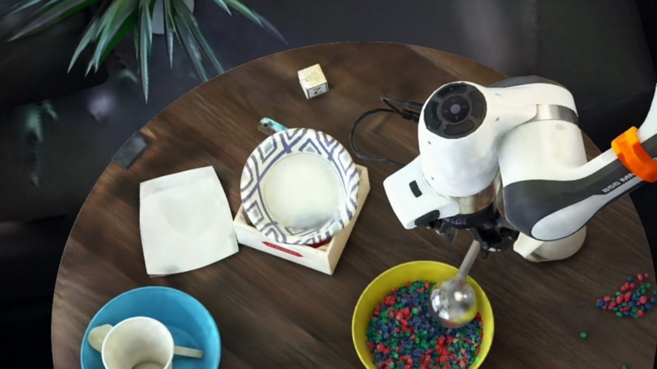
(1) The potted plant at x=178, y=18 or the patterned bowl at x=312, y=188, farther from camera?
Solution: The potted plant
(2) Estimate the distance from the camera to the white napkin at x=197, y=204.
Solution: 3.21 meters
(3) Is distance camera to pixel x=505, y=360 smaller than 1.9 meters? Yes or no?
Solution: No
